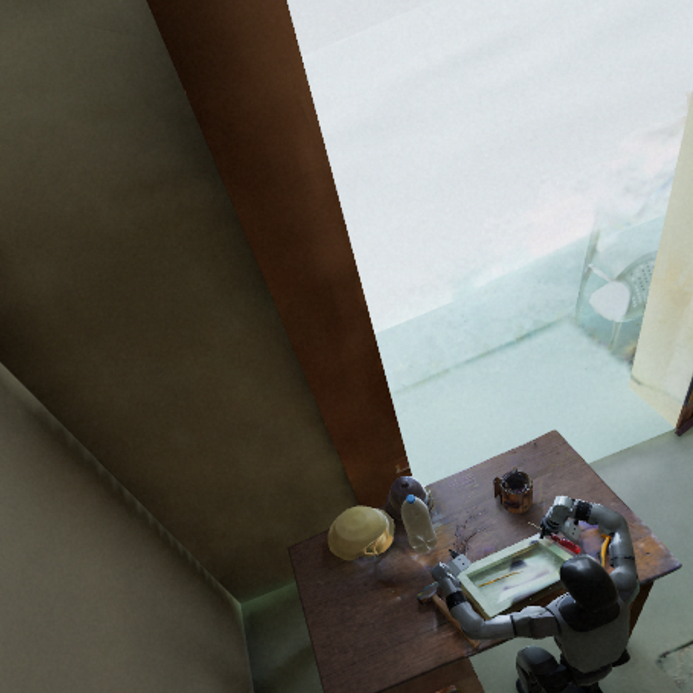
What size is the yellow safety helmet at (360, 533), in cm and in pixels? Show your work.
True size ≈ 26.7 cm
Edges: (328, 533), (393, 533)
Size in the image = 393 − 328 = 65 px
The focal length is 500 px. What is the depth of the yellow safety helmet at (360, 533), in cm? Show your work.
Depth = focal length × true size / size in the image = 500 × 26.7 / 65 = 205.4 cm
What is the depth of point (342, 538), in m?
1.999
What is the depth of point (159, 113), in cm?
126.7
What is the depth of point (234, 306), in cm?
167.2
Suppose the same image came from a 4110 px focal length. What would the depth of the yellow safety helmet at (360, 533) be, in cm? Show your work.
Depth = focal length × true size / size in the image = 4110 × 26.7 / 65 = 1688.3 cm
